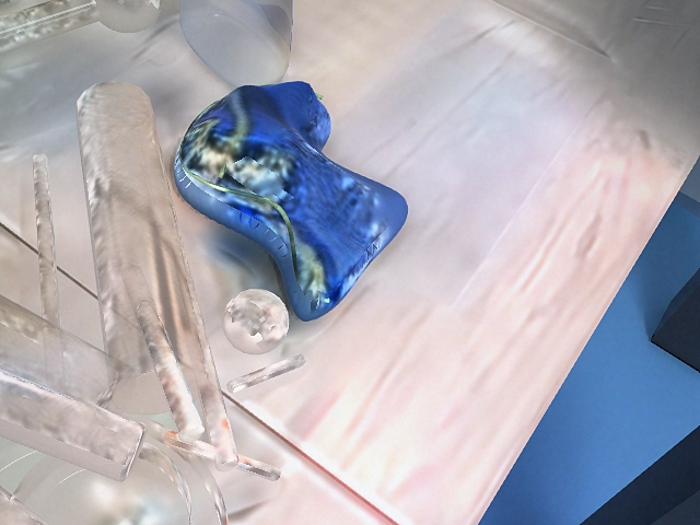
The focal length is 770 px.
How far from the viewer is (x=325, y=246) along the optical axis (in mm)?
396

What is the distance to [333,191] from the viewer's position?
1.345ft

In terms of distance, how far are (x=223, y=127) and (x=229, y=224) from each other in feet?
0.171

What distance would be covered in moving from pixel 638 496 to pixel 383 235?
492 mm

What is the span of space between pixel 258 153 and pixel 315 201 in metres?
0.039

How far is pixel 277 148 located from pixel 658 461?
0.561 m

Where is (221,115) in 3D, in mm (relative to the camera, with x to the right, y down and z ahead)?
(-71, -81, 423)

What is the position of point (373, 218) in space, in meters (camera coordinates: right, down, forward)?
(0.013, -0.024, 0.417)

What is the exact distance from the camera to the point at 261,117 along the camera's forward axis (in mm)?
419

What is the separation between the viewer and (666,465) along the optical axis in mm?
729

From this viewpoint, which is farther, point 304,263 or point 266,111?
point 266,111

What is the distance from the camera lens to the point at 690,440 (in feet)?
2.319

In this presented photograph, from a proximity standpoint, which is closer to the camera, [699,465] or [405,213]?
[405,213]

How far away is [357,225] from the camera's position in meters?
0.414

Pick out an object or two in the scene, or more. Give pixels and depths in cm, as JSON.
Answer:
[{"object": "clear cylinders", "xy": [159, 272], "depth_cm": 34.8}]

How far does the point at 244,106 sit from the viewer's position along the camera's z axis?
0.427 metres

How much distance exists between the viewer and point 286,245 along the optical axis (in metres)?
0.401
